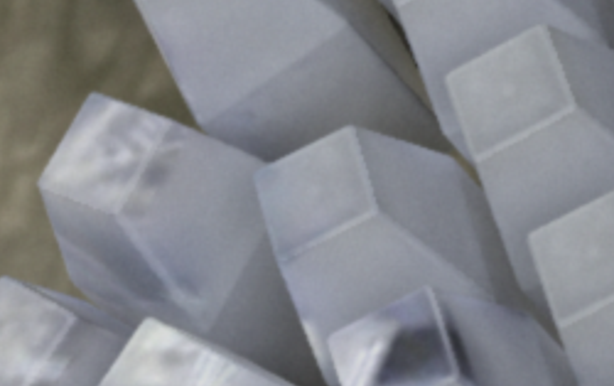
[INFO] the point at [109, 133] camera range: 1204 millimeters
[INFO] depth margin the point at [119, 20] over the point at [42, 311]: 200 millimeters
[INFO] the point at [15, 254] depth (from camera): 1360 millimeters
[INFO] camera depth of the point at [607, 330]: 1110 millimeters
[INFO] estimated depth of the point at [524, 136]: 1140 millimeters
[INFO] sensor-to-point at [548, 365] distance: 1161 millimeters
